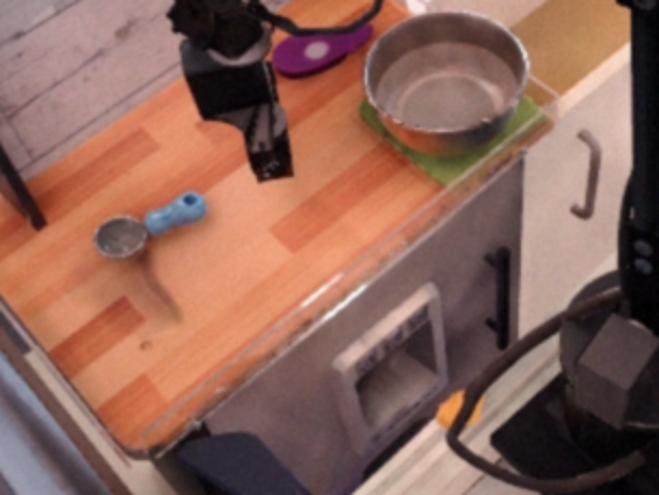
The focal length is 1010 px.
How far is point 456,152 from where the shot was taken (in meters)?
0.73

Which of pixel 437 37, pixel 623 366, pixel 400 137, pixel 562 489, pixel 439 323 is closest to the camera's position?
pixel 623 366

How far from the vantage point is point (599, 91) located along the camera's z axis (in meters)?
0.88

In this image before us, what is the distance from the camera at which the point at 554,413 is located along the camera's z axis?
0.61 meters

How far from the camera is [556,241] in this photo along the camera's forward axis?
1035 mm

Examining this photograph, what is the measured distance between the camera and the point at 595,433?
0.57 metres

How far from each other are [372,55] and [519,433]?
30.1 cm

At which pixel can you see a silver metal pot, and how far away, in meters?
[431, 85], 0.786 meters

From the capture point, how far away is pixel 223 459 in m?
0.65

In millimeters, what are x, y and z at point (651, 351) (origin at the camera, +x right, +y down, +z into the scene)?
(157, 51, 486)

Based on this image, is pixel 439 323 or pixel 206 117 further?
pixel 439 323

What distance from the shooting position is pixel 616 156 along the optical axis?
39.54 inches

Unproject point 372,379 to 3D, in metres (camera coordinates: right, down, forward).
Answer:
(0.041, 0.125, 0.959)

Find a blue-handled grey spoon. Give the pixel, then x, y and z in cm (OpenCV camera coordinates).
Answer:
(126, 238), at (-14.8, -0.6, 75.1)

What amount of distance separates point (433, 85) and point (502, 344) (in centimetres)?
31.0

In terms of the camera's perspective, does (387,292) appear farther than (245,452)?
Yes

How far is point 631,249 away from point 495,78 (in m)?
0.34

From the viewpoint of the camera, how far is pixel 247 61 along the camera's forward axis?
602 millimetres

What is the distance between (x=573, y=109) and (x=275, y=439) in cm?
38.0
